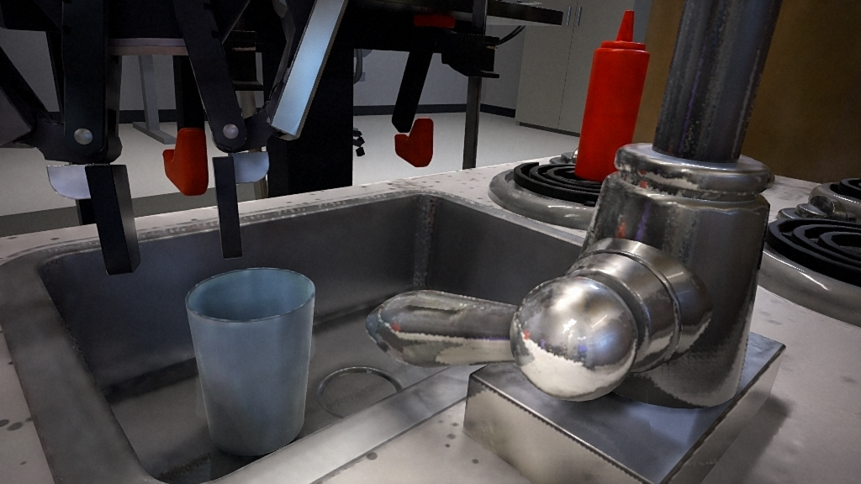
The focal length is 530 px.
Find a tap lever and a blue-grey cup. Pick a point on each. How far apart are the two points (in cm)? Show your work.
Tap lever: at (577, 349), depth ≈ 9.6 cm
Blue-grey cup: at (242, 412), depth ≈ 20.5 cm
Offset in the image plane ≈ 11.0 cm
Depth offset = 20.5 − 9.6 = 10.9 cm
Distance = √(offset in the image plane² + depth offset²) = √(11.0² + 10.9²) = 15.5 cm
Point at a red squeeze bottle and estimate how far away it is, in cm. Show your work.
Position in the image: (610, 102)
Edges: (595, 181), (631, 11)
Span in pixels = √((631 − 595)² + (181 − 11)²) = 174 px
Physical span ≈ 10.6 cm
Distance from the camera = focal length × physical span ÷ span in pixels = 530 × 10.6 ÷ 174 = 32.3 cm
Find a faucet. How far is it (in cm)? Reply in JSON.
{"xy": [694, 131], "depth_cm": 11.8}
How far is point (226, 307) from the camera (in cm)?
22.9
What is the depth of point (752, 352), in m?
0.155
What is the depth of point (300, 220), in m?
0.298
